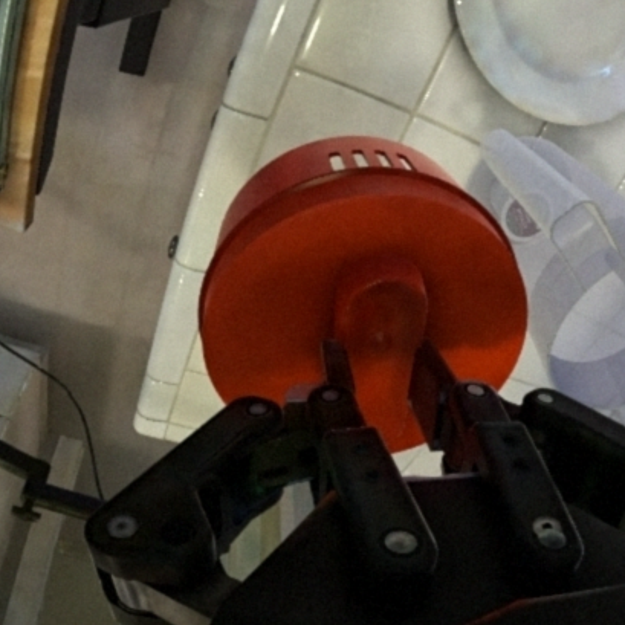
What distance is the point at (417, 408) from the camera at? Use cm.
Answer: Approximately 15.8 centimeters.
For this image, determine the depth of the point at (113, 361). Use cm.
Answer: It's roughly 174.6 centimeters from the lens.
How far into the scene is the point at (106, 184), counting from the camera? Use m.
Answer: Roughly 1.344 meters from the viewpoint.
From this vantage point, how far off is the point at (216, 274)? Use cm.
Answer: It's roughly 16.5 centimeters from the lens.
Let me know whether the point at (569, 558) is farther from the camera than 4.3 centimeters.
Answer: yes
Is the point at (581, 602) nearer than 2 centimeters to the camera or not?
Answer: no
